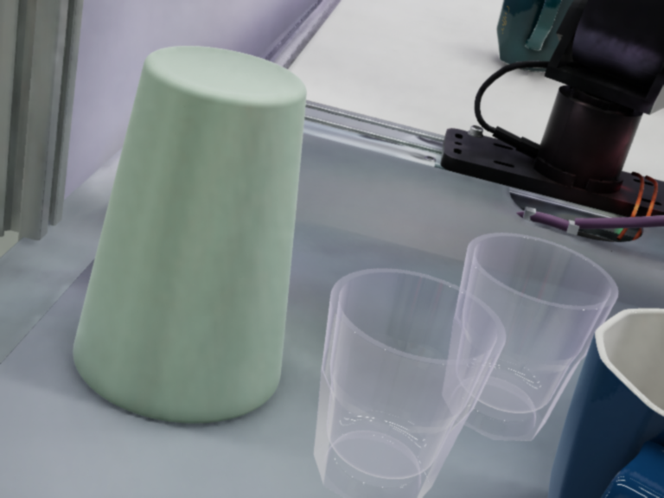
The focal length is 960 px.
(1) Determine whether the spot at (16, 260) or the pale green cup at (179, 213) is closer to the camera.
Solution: The pale green cup at (179, 213) is the nearer one.
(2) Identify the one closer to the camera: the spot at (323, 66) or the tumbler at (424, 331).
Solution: The tumbler at (424, 331) is the nearer one.
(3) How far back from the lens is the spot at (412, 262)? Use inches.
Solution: I'd estimate 21.5 in.
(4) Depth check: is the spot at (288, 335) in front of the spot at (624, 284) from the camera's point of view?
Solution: yes
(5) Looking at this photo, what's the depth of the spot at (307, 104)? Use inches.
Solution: 30.3 in or so.
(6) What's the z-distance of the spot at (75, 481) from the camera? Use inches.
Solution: Its depth is about 13.2 in.
